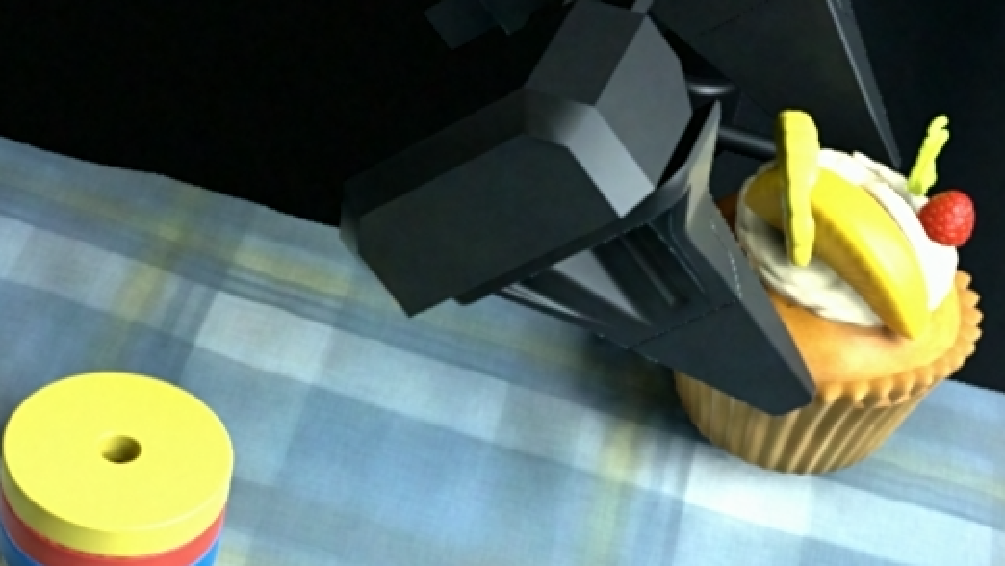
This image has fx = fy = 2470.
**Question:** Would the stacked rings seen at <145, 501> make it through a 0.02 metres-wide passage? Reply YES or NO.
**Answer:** NO

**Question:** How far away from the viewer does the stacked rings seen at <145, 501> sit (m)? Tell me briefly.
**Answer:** Looks like 0.461 metres.

